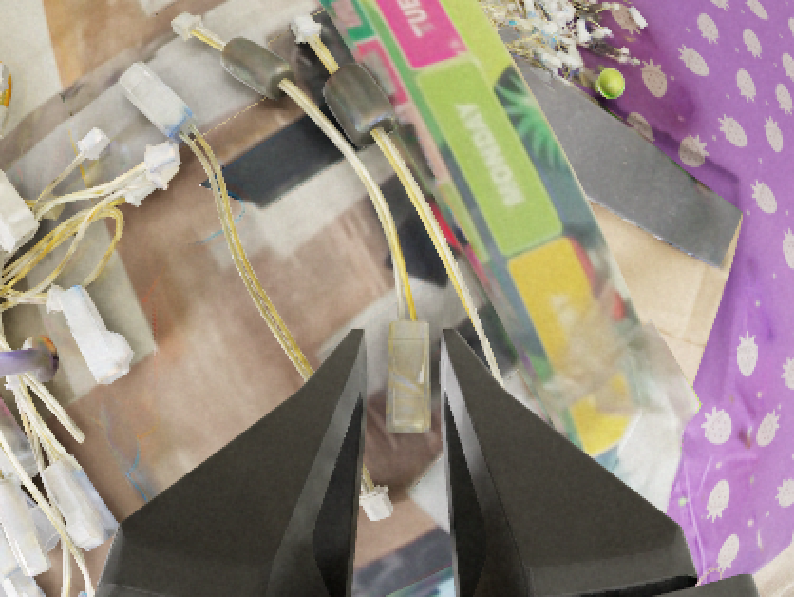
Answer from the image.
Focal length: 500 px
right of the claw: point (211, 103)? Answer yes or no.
no

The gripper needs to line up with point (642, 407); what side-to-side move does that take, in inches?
Roughly 3.3 in right for point (642, 407).

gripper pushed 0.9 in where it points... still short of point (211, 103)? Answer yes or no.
yes

